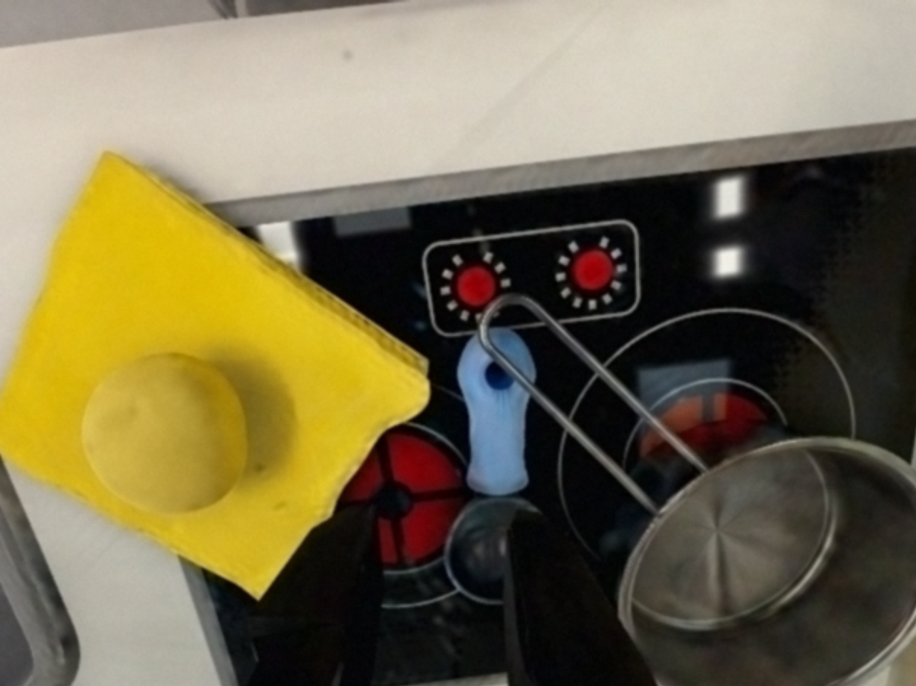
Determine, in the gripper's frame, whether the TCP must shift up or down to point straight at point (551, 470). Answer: down
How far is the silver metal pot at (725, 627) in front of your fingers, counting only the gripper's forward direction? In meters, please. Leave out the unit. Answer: 0.038
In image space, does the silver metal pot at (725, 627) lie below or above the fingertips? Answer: Below
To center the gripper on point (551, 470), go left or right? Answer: right
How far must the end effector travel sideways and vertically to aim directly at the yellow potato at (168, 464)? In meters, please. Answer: 0.065 to the left, 0.018 up
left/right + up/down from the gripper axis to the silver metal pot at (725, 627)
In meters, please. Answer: 0.109 to the right, 0.079 down
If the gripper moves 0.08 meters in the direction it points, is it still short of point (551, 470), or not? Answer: No
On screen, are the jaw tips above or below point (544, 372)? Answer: Below
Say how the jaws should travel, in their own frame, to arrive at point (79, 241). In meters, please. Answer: 0.103 to the left, 0.066 up, 0.043 forward
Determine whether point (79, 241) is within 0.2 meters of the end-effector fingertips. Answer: Yes
